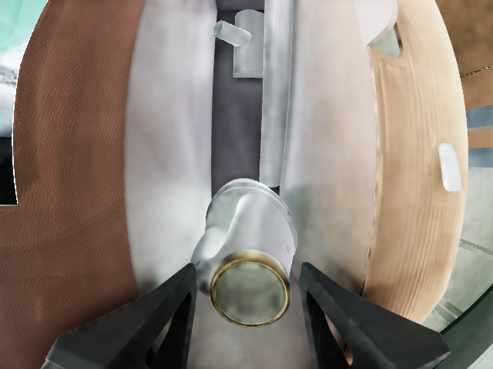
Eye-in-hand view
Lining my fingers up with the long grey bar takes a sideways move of 2.4cm to the right.
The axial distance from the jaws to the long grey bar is 12.7cm.
